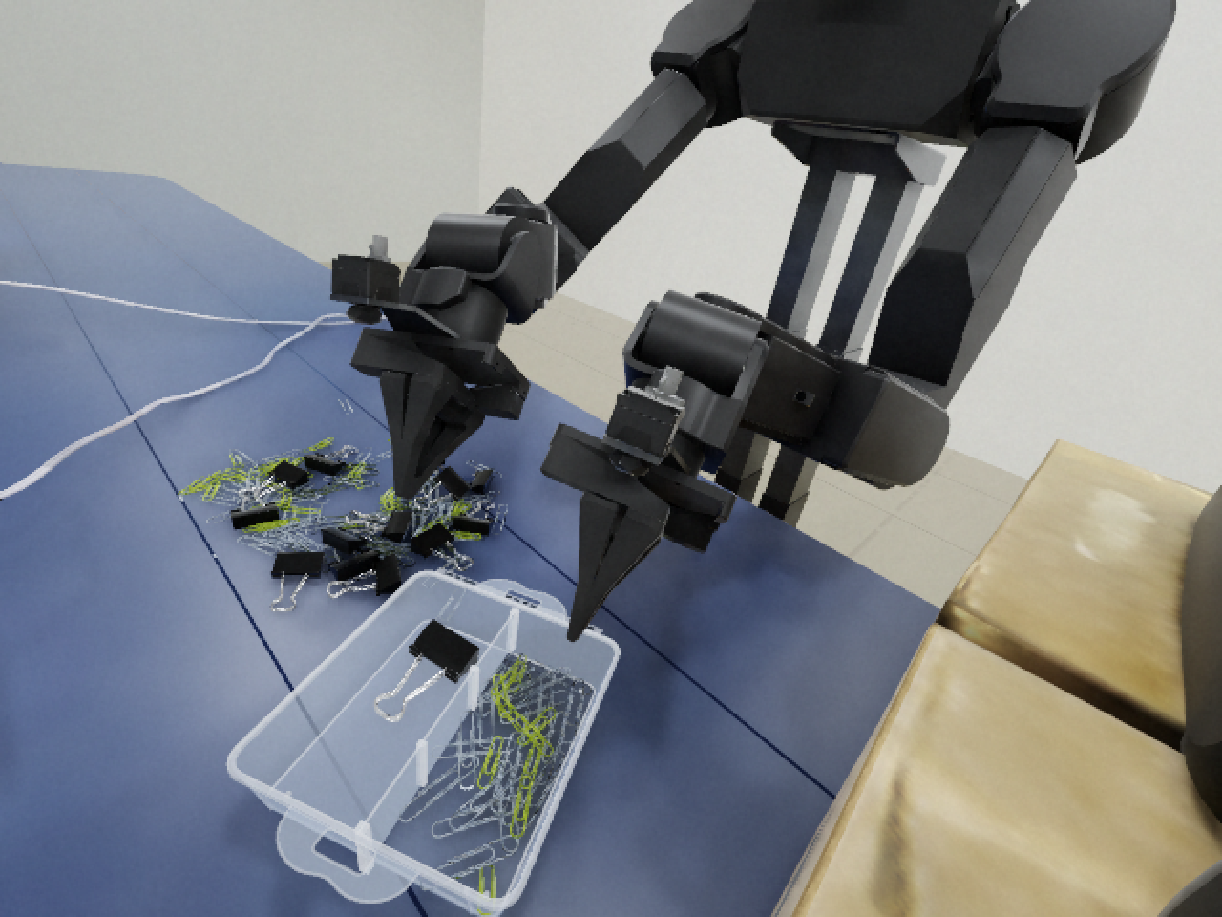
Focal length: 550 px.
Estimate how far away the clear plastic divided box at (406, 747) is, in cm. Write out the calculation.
Real size ≈ 17.7 cm
Edge pixels: (345, 897), (476, 581)
Size in pixels = √((476 - 345)² + (897 - 581)²) = 342 px
Distance from the camera = focal length × real size / size in pixels = 550 × 17.7 / 342 = 28.5 cm
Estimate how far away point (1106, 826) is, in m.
0.15
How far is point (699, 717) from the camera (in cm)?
35.4
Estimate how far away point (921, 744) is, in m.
0.17
